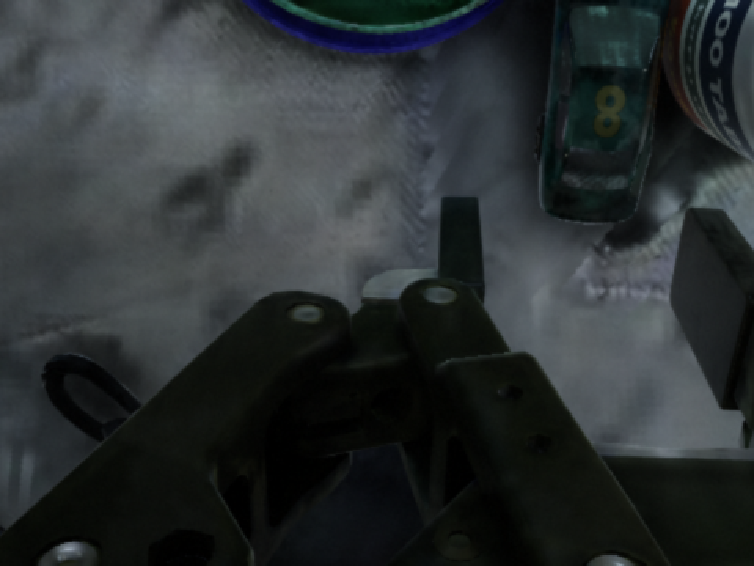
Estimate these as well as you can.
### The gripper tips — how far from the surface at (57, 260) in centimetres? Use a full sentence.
The separation between the fingertips and the surface at (57, 260) measures 14.0 cm.

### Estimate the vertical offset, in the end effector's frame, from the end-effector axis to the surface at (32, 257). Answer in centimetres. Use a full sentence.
In end-effector coordinates, the vertical delta from the gripper's pointing axis to the surface at (32, 257) is 2.7 cm down.

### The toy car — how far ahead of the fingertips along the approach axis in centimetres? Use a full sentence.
Along the gripper's pointing direction, the toy car lies ahead of the fingertips by 3.4 cm.

